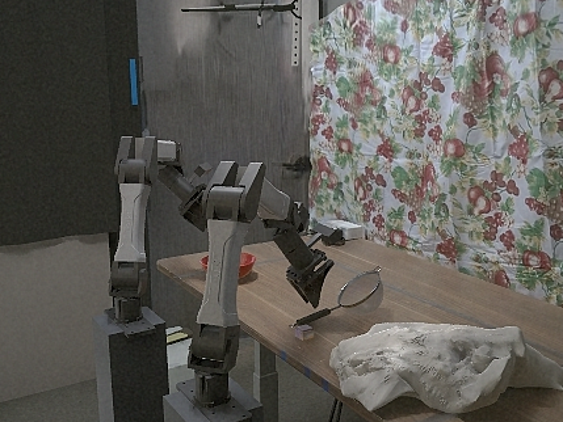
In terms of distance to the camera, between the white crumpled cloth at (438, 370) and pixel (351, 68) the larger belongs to pixel (351, 68).
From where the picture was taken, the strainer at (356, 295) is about 1.72 metres away.
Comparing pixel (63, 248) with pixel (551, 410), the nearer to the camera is pixel (551, 410).
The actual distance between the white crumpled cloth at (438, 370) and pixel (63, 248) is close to 2.35 metres.
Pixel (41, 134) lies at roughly 2.98 metres from the camera.
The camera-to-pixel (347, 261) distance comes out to 2.14 metres.
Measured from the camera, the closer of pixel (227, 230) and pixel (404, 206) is pixel (227, 230).
